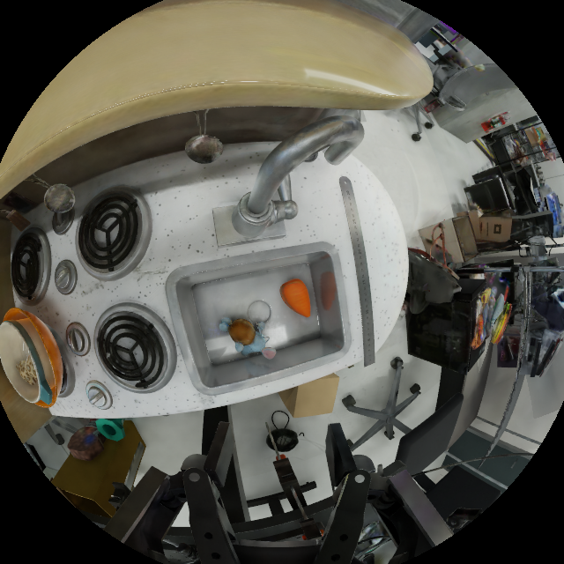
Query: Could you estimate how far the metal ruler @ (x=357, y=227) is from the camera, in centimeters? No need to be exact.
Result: 32 centimeters
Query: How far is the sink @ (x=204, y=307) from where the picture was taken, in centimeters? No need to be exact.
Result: 32 centimeters
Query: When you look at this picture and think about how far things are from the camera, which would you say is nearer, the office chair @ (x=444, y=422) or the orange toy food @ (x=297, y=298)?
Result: The orange toy food
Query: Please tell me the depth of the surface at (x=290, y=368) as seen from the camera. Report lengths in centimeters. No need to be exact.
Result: 29 centimeters
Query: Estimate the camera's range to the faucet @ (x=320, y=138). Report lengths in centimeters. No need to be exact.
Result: 10 centimeters
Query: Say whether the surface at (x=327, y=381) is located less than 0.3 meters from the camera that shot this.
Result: No
